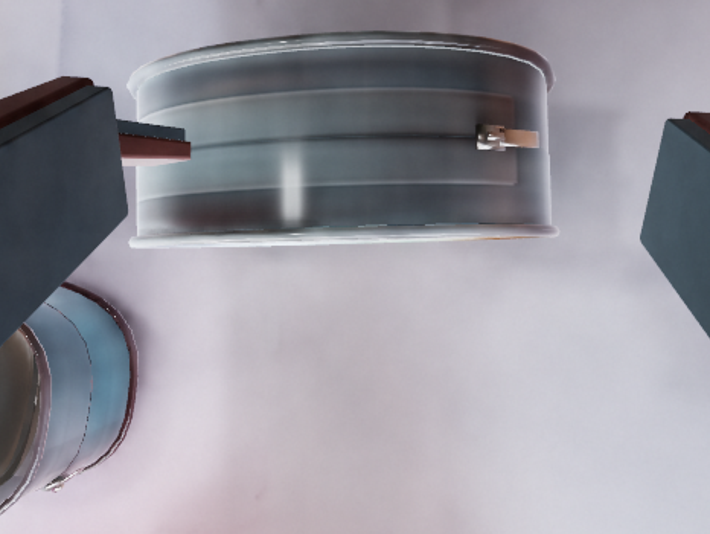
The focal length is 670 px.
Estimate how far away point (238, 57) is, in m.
0.21
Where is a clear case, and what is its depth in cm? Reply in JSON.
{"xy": [436, 165], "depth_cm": 20.2}
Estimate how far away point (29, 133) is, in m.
0.07
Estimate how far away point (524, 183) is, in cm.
21.8
